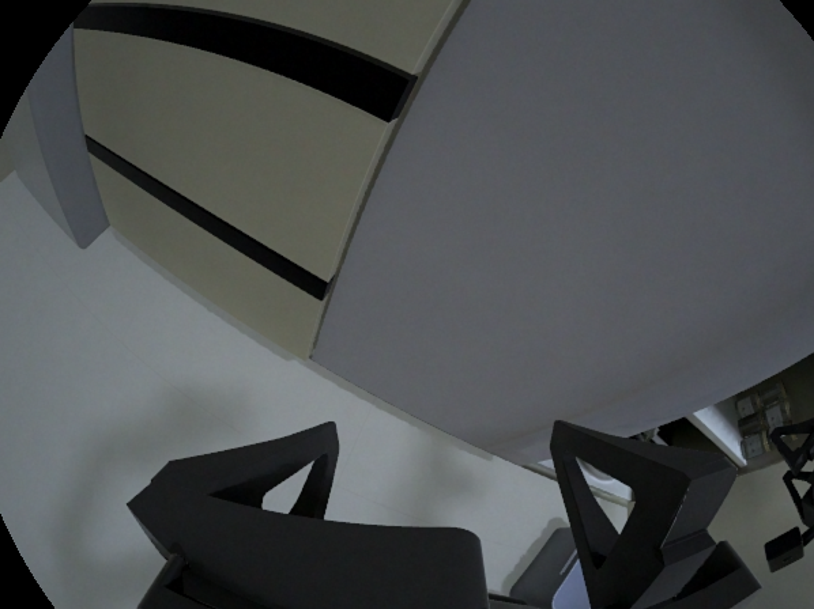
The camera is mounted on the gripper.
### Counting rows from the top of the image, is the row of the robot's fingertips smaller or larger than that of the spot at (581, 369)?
Larger.

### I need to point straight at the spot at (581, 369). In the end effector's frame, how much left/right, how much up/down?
164 mm right / 63 mm down.

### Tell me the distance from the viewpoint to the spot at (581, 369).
About 347 mm.

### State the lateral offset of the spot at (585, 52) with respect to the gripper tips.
86 mm right.

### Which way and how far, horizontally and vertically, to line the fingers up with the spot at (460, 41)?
12 mm right / 210 mm up.

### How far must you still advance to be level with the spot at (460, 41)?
About 83 mm.

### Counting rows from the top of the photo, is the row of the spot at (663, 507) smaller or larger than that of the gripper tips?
Larger.

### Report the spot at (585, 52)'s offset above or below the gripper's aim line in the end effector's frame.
200 mm up.

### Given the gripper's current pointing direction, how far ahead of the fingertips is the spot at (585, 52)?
About 61 mm.

